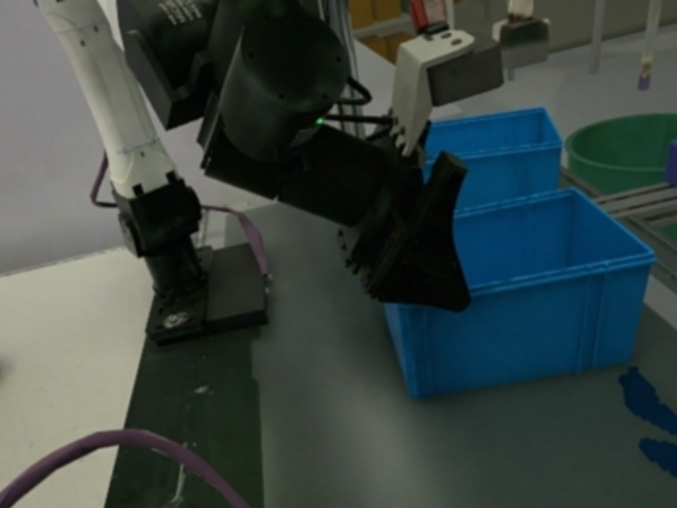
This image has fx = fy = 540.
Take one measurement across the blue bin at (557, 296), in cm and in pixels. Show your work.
True size ~ 17.2 cm
Edges: (505, 200), (537, 377)
Apparent size = sqrt((537 - 505)**2 + (377 - 200)**2) = 180 px
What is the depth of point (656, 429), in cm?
41.0
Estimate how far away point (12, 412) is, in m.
0.597
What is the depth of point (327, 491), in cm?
42.4
